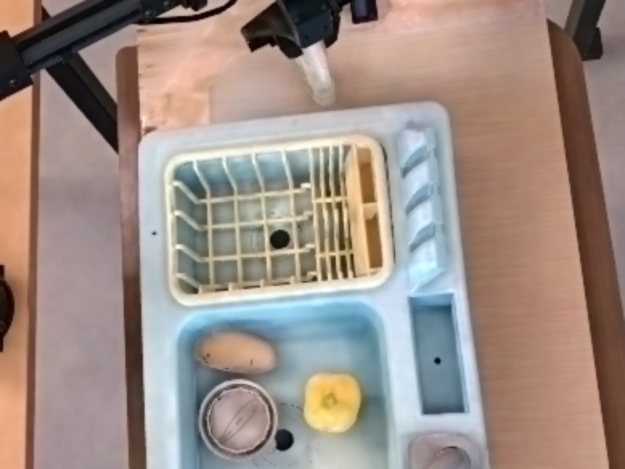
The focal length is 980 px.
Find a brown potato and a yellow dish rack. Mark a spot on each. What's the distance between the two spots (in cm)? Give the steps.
Brown potato: pixel (230, 354), depth ~ 81.1 cm
Yellow dish rack: pixel (371, 246), depth ~ 82.0 cm
Gap across the image ~ 14.9 cm
Depth gap = 82.0 - 81.1 = 0.9 cm
Total distance = sqrt(gap across the image**2 + depth gap**2) = sqrt(14.9**2 + 0.9**2) = 14.9 cm
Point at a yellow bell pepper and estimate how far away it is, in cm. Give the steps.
Position in the image: (338, 399)
Edges: (329, 431), (334, 374)
Apparent size = sqrt((334 - 329)**2 + (431 - 374)**2) = 57 px
True size ~ 4.5 cm
Depth = focal length * true size / apparent size = 980 * 4.5 / 57 = 77.4 cm
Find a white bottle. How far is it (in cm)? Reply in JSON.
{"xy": [320, 73], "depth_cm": 81.7}
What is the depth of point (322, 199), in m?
0.835
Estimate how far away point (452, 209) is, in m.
0.778
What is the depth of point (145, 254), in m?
0.821
